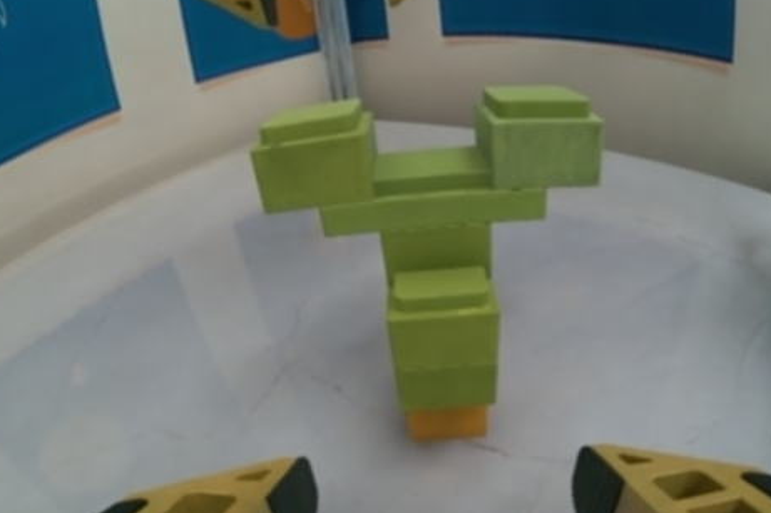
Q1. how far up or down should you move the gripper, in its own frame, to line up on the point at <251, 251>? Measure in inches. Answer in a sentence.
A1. The up/down offset of the point at <251, 251> from the tool axis, in the tool frame, is 1.2 inches down.

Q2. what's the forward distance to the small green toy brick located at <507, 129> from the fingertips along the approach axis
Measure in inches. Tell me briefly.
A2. 1.8 inches.

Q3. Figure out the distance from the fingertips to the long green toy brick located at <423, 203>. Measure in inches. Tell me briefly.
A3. Approximately 2.7 inches.

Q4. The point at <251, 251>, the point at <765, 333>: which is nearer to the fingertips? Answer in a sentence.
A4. The point at <765, 333> is the closer one.

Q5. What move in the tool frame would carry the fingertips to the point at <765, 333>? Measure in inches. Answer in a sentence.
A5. Using the gripper's own axes, the move from the fingertips to the point at <765, 333> is 7.8 inches to the right, 1.1 inches down and 4.5 inches forward.

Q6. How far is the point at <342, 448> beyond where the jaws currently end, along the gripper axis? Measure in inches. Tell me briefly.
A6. 2.7 inches in the pointing direction.

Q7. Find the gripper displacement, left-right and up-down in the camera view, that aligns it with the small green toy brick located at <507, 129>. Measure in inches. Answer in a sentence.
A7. 0.6 inches to the right and 2.6 inches up should do it.

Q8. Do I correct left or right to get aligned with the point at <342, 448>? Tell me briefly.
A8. The point at <342, 448>? left.

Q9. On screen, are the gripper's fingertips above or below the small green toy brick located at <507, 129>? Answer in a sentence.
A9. In the 2D image, the gripper's fingertips are below the small green toy brick located at <507, 129>.

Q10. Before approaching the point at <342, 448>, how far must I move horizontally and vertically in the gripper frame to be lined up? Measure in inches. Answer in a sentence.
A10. To line the gripper up with the point at <342, 448> in its own frame, it should move 1.5 inches to the left and 2.3 inches down.

